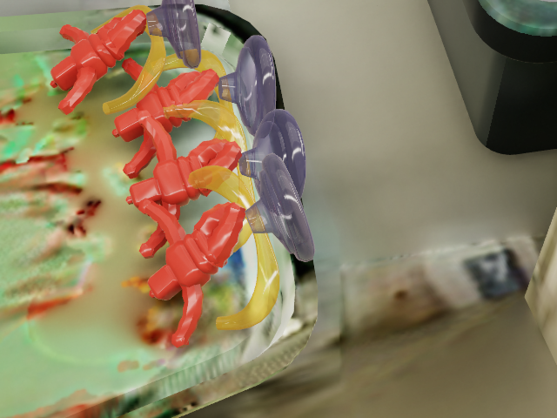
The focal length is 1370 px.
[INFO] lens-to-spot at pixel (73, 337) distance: 46 centimeters
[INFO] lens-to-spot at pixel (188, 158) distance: 48 centimeters
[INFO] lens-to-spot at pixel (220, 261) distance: 45 centimeters
